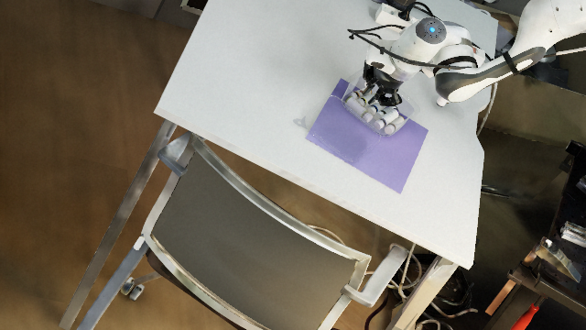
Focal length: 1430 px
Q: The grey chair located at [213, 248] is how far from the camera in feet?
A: Around 10.4 ft
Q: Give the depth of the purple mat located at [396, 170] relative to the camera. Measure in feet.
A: Around 11.2 ft
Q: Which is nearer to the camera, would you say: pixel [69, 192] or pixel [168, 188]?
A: Pixel [168, 188]
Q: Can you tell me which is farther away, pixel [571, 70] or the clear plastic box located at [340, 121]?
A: Pixel [571, 70]
